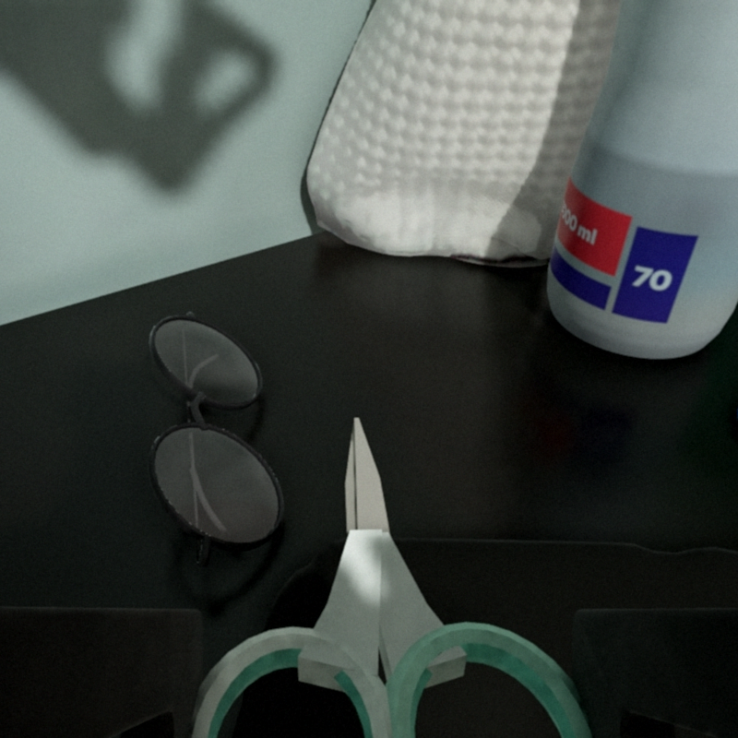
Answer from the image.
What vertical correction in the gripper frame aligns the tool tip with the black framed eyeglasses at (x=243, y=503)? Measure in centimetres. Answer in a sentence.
In the gripper frame, the vertical correction needed to align with the black framed eyeglasses at (x=243, y=503) is 1.1 centimetres down.
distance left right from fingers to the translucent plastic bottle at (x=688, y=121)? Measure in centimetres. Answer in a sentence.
For the fingers to line up with the translucent plastic bottle at (x=688, y=121), the hand should shift 12.1 centimetres right.
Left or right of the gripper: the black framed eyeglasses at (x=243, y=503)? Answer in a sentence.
The black framed eyeglasses at (x=243, y=503) is positioned to the gripper's left.
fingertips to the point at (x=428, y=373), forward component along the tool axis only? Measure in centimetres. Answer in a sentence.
The remaining forward travel before the fingers are even with the point at (x=428, y=373) is 21.7 centimetres.
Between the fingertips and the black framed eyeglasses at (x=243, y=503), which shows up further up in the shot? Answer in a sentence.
In the shot, the black framed eyeglasses at (x=243, y=503) appears further up.
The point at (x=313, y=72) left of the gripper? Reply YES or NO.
YES
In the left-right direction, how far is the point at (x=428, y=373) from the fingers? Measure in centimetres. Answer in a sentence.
Taken left-right from the claw, the point at (x=428, y=373) is located 3.3 centimetres right.
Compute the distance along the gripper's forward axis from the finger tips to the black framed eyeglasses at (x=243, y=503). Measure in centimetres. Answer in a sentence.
The remaining forward travel before the fingers are even with the black framed eyeglasses at (x=243, y=503) is 13.9 centimetres.
